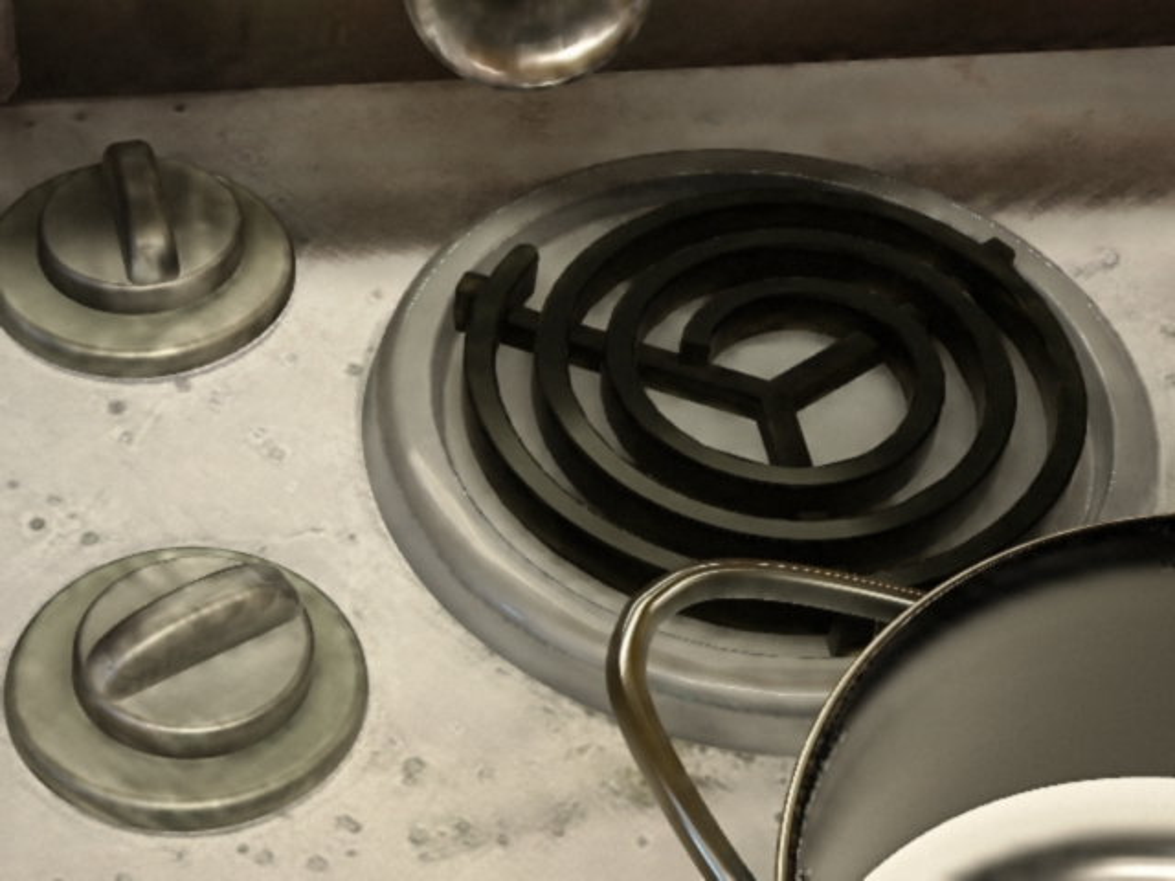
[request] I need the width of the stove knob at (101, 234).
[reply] 35mm
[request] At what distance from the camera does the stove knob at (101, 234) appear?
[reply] 460mm
